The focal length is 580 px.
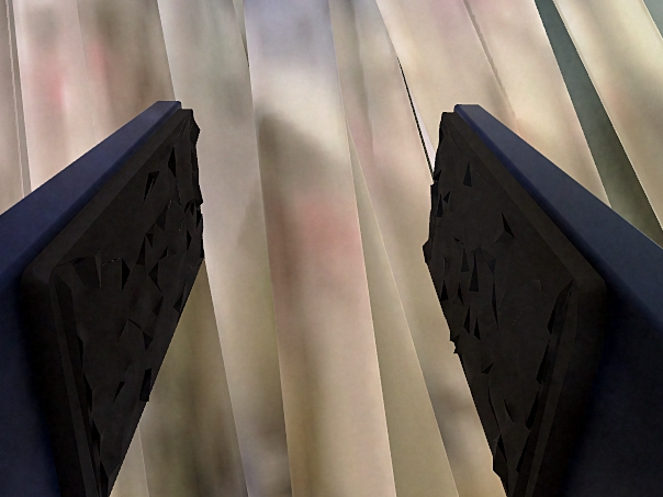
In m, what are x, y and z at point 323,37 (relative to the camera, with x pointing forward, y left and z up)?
(0.114, 0.002, 0.042)

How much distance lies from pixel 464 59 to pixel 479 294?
0.075 m

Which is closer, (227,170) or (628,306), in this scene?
(628,306)

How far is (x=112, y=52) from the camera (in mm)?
115

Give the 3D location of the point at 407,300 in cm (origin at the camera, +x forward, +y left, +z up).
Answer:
(12.0, -1.5, -1.0)

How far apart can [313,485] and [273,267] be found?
3.8 cm

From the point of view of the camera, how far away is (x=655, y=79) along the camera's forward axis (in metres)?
0.130

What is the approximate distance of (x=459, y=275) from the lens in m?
0.073

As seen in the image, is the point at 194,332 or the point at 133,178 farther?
the point at 194,332

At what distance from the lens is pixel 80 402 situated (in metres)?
0.046

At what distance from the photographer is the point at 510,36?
0.430 feet

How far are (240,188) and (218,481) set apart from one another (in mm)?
55

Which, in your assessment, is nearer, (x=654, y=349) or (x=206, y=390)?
(x=654, y=349)

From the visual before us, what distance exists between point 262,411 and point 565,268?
3.07 inches

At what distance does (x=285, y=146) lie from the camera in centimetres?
11.0

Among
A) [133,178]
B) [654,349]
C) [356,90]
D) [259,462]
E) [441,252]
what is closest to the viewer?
[654,349]

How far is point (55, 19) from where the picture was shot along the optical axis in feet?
0.395

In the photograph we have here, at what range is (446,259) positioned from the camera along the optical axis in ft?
0.263

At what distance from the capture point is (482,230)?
0.062 meters

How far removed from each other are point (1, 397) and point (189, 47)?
0.099 metres

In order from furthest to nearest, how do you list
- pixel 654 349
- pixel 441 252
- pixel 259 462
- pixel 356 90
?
pixel 356 90 > pixel 259 462 > pixel 441 252 > pixel 654 349

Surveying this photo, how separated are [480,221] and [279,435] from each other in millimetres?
64

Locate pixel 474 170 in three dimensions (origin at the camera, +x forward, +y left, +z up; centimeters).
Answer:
(6.5, -1.6, 0.9)
